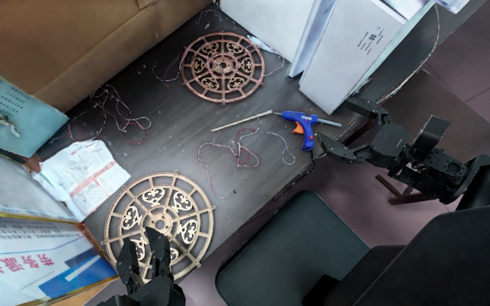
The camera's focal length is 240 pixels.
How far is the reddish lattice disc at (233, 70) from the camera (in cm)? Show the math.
Real size ≈ 26.3 cm
Edge pixels: (183, 54), (261, 80)
Apparent size = √((261 - 183)² + (80 - 54)²) = 82 px
Distance from the camera = focal length × real size / apparent size = 240 × 26.3 / 82 = 77.0 cm
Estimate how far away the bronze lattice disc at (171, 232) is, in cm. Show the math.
Real size ≈ 26.6 cm
Edge pixels: (114, 201), (205, 251)
Apparent size = √((205 - 114)² + (251 - 201)²) = 104 px
Distance from the camera = focal length × real size / apparent size = 240 × 26.6 / 104 = 61.4 cm
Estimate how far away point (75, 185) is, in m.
0.62
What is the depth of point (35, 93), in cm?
52.2
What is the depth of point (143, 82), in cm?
73.6
